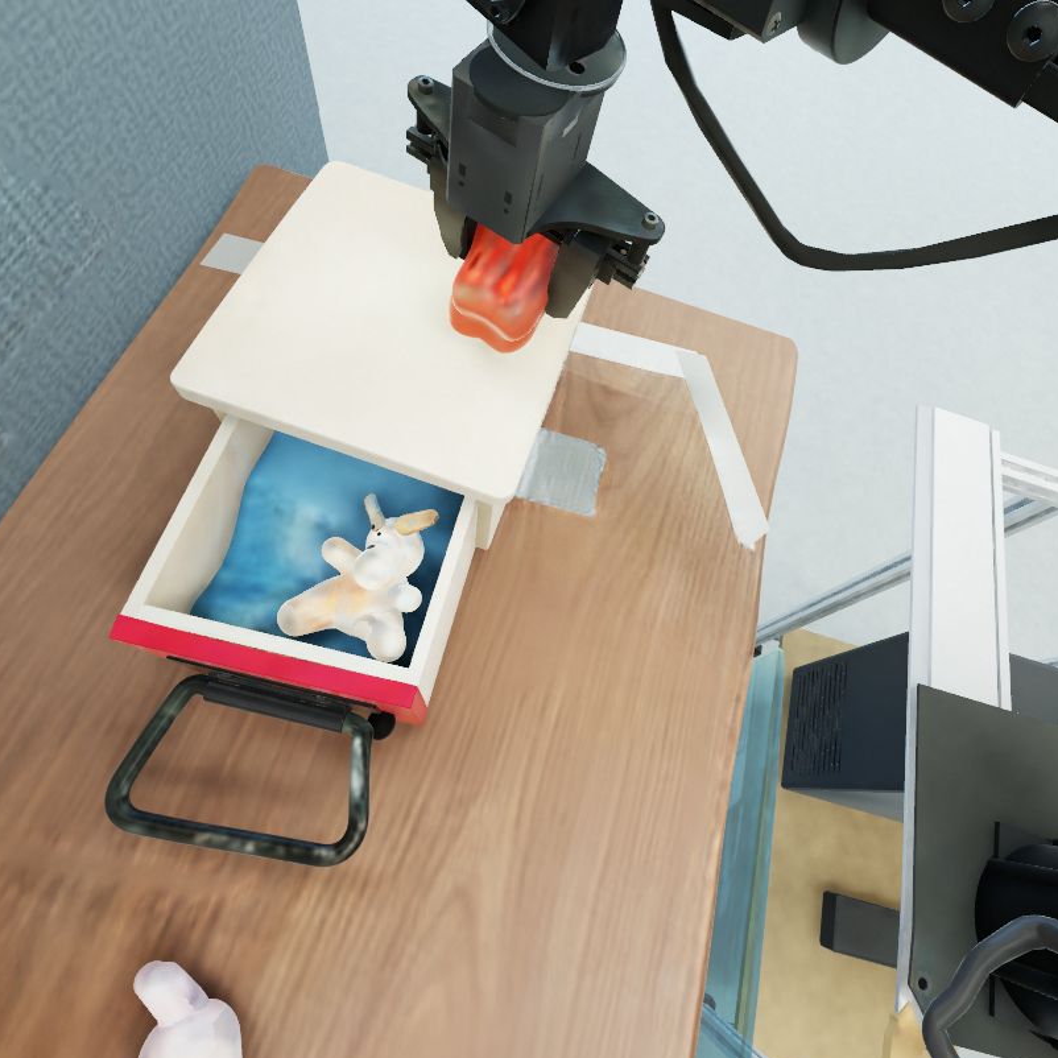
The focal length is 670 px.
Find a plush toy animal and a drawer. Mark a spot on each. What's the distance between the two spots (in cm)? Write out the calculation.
Plush toy animal: pixel (368, 615), depth ≈ 28.3 cm
Drawer: pixel (314, 693), depth ≈ 27.2 cm
Difference in the image plane ≈ 3.4 cm
Depth difference = 28.3 - 27.2 = 1.1 cm
Straight-line distance = √(difference in the image plane² + depth difference²) = √(3.4² + 1.1²) = 3.6 cm
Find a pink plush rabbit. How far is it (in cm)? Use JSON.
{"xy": [197, 1040], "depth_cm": 25.0}
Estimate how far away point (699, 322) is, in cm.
47.8
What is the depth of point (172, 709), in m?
0.28
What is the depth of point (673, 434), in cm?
43.5
